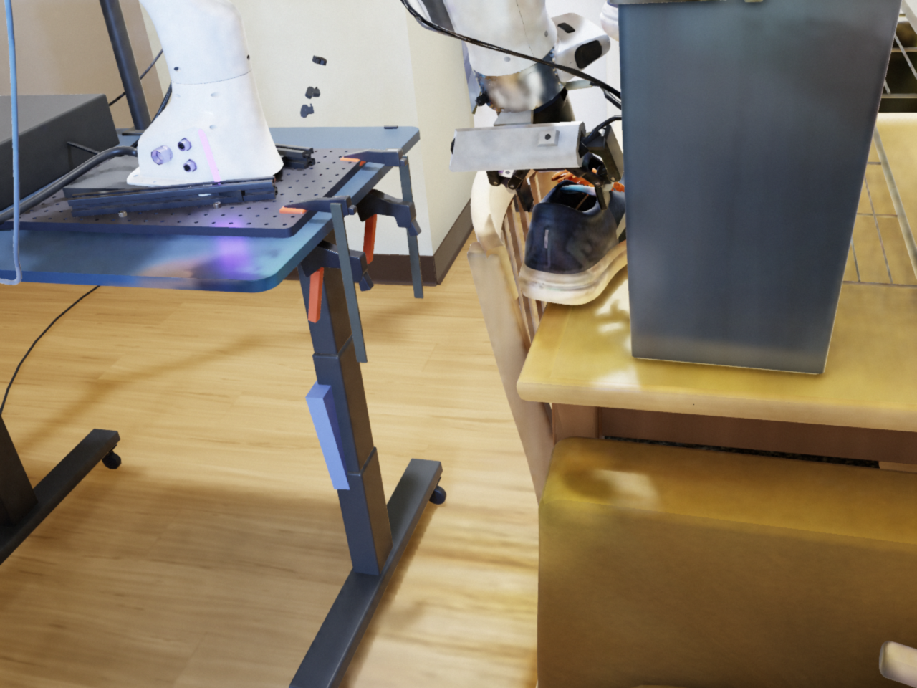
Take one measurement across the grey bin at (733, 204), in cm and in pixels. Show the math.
Actual size ≈ 19.7 cm
Opposite edges: (624, 187), (862, 187)
Size in pixels = 862 - 624 = 238 px
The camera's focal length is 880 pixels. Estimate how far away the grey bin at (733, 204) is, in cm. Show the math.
Depth = focal length · actual size / size in pixels = 880 · 19.7 / 238 = 72.8 cm
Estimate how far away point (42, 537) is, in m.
1.90
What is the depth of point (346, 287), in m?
1.18
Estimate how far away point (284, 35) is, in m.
2.47
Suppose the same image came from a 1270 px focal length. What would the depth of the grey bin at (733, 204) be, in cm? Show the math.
Depth = focal length · actual size / size in pixels = 1270 · 19.7 / 238 = 105.1 cm
